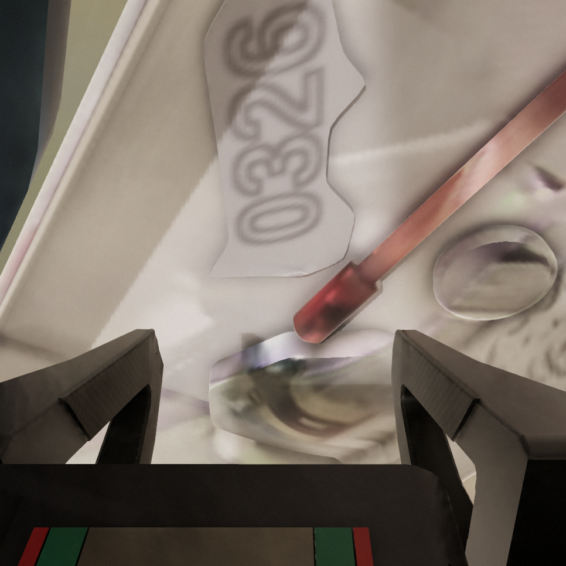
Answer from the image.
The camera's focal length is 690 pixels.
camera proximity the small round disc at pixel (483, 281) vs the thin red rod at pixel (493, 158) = the thin red rod
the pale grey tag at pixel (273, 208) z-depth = 0.206 m
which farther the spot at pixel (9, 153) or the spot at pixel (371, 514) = the spot at pixel (9, 153)
